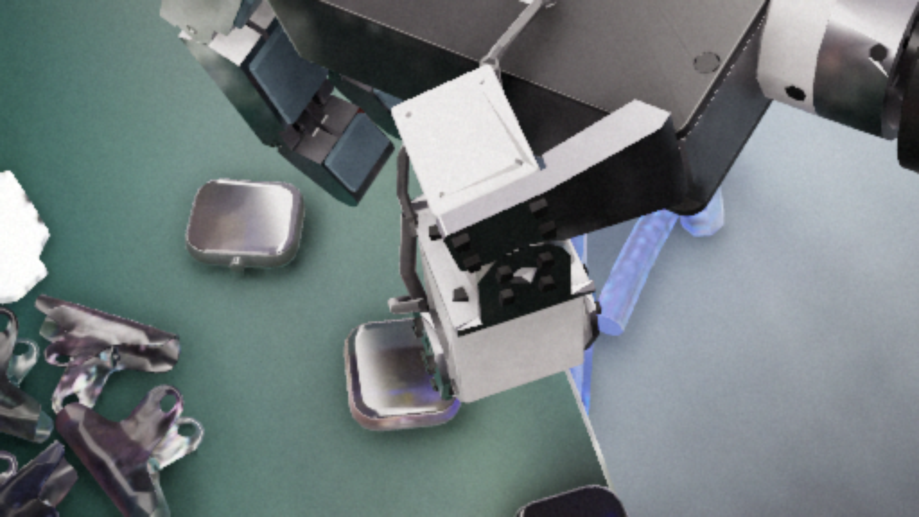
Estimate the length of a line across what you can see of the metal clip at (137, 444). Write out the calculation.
Actual size: about 3.7 cm
Edges: (95, 478), (182, 410)
Apparent size = sqrt((182 - 95)^2 + (478 - 410)^2) = 110 px
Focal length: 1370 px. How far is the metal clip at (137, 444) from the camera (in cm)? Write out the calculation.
Distance from the camera = focal length * actual size / apparent size = 1370 * 3.7 / 110 = 46.1 cm
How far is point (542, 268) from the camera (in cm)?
28.6
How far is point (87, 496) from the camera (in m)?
0.464
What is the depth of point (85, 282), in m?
0.521
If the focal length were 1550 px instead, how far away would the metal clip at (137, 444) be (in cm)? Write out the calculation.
Distance from the camera = focal length * actual size / apparent size = 1550 * 3.7 / 110 = 52.1 cm
